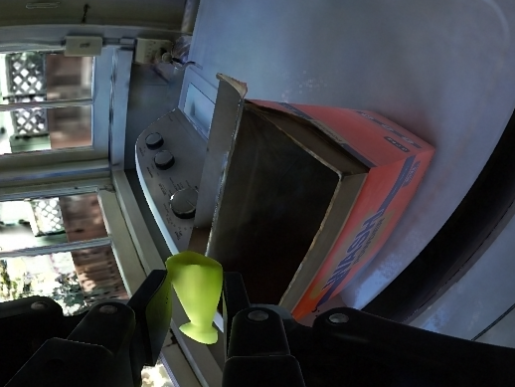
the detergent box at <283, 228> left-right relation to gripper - right
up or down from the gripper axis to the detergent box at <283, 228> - down
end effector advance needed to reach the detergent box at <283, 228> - 9.9 inches
